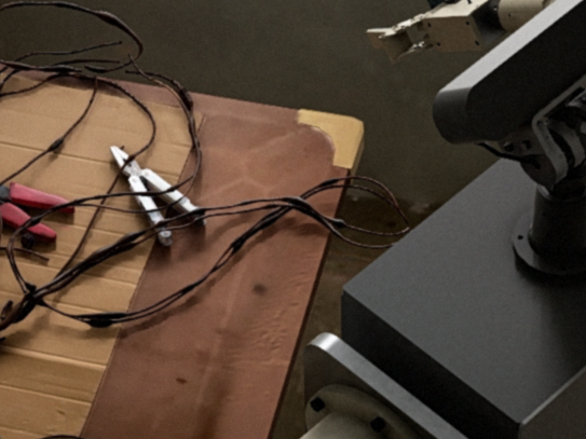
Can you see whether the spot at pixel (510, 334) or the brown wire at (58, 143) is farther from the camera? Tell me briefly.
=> That would be the brown wire at (58, 143).
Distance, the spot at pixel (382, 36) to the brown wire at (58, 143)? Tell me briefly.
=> Approximately 0.39 m.
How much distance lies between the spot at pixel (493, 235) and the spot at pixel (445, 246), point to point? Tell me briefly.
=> That's roughly 0.04 m.
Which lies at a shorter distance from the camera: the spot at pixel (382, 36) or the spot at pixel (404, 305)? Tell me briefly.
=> The spot at pixel (404, 305) sits closer.
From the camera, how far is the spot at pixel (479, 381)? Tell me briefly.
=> Looks like 1.81 m.
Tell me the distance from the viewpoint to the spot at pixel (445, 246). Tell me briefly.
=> Close to 1.89 m.
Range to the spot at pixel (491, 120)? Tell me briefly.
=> 1.74 m, roughly.
